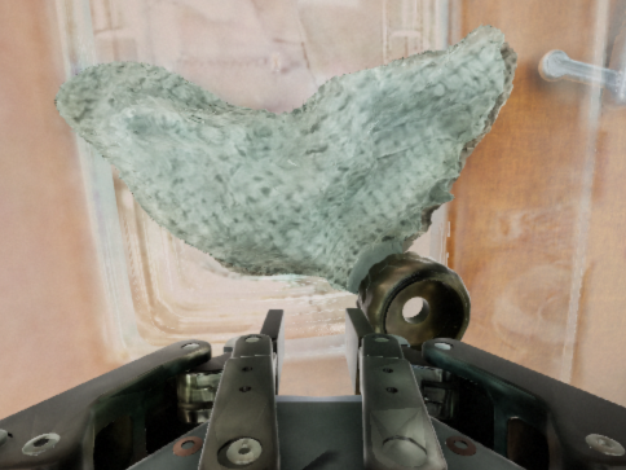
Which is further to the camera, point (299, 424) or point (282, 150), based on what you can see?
point (282, 150)

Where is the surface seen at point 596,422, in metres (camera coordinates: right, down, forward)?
(0.054, 0.036, 0.064)

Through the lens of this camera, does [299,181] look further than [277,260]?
No

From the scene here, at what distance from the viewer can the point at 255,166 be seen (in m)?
0.132

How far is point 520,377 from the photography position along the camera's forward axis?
8.2 centimetres

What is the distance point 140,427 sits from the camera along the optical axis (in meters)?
0.082

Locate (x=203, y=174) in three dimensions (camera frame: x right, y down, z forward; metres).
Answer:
(-0.043, -0.024, 0.130)

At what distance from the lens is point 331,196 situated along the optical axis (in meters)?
0.139

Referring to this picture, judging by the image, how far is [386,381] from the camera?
72 millimetres

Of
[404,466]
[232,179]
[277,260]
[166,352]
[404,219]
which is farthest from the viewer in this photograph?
[404,219]

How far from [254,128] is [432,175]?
0.086 meters

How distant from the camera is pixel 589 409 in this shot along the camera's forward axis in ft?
0.224

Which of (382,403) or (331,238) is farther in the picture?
(331,238)

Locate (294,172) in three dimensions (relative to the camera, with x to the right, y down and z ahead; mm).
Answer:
(-8, -25, 134)

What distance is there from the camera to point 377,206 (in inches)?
6.20

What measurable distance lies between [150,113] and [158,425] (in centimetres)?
11.7

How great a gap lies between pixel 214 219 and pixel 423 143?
0.327 feet

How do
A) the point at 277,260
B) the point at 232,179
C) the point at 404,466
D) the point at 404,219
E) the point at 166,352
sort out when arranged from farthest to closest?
the point at 404,219 → the point at 277,260 → the point at 232,179 → the point at 166,352 → the point at 404,466

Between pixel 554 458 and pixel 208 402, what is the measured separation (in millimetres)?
87

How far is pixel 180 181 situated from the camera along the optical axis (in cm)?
13.5

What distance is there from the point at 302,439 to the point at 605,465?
0.165 feet

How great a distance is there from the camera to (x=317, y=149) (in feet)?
0.430

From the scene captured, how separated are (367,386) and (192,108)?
14.8cm
